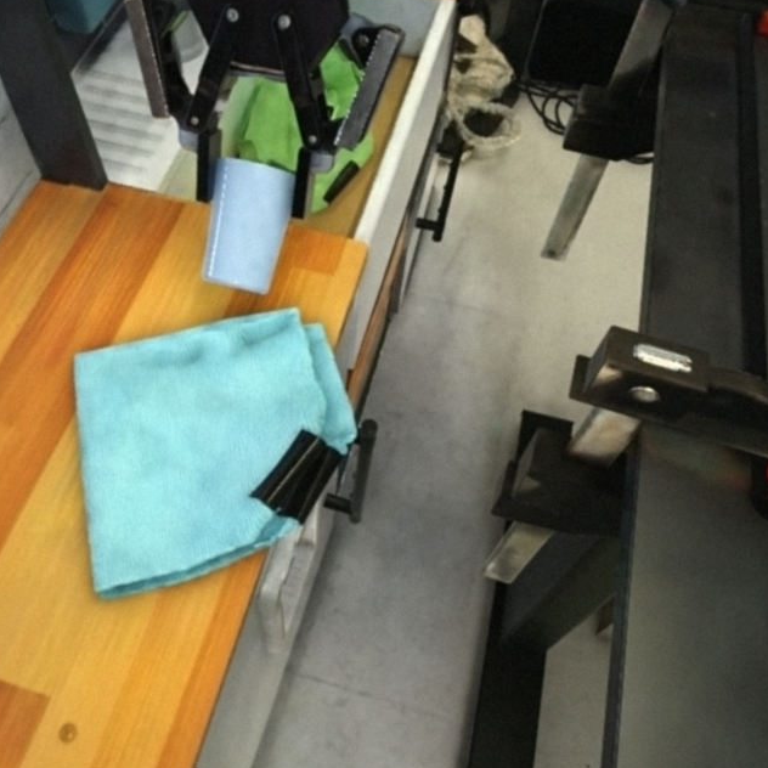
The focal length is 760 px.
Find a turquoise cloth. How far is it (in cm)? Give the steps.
Pixel: (184, 470)
Opposite edges: (82, 479), (353, 416)
Size in the image = √((353 − 82)² + (479 − 416)²) = 278 px
Physical size ≈ 15.6 cm
Depth = focal length × physical size / size in the image = 760 × 15.6 / 278 = 42.6 cm
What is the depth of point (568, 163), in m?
1.39
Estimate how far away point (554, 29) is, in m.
1.40
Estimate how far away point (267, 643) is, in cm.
62.3
